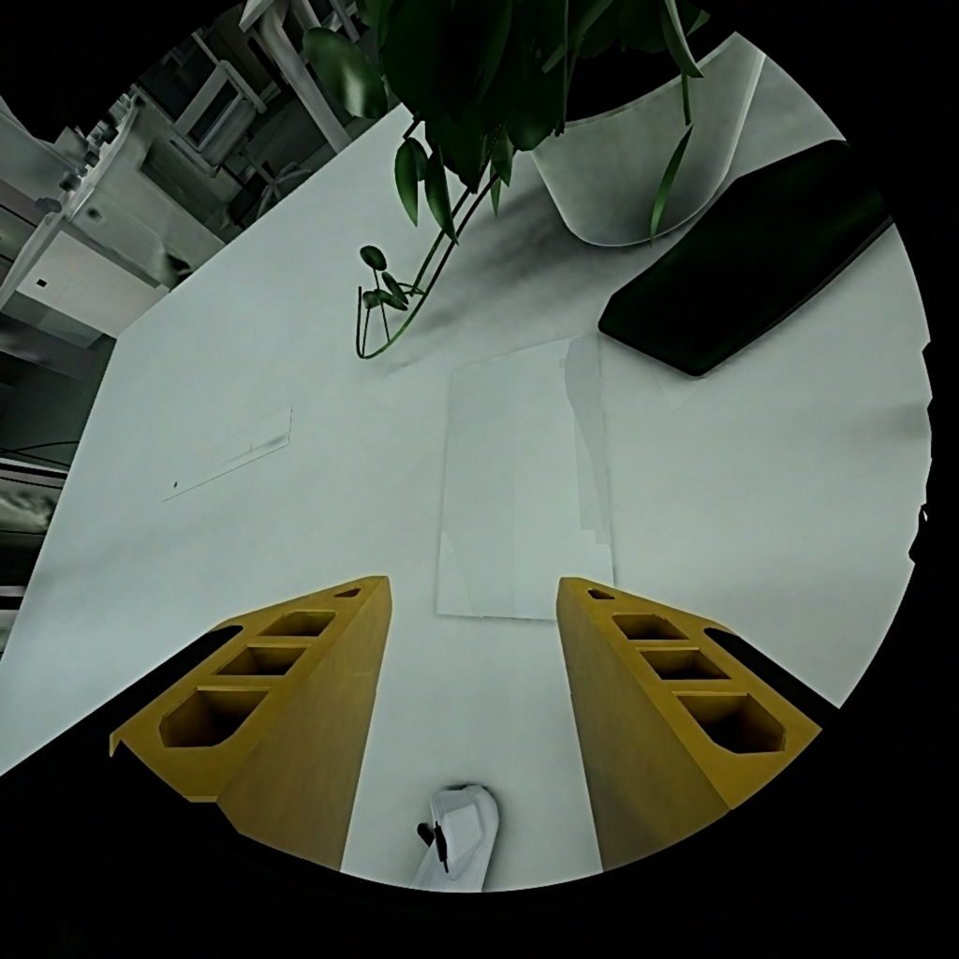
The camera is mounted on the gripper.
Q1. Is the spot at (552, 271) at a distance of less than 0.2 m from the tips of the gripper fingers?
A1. No.

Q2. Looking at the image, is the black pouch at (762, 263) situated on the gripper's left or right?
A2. right

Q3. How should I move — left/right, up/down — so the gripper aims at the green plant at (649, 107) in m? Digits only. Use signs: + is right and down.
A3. 0.110, -0.172

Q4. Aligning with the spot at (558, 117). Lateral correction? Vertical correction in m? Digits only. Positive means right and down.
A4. 0.046, -0.153

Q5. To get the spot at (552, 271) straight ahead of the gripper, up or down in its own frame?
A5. up

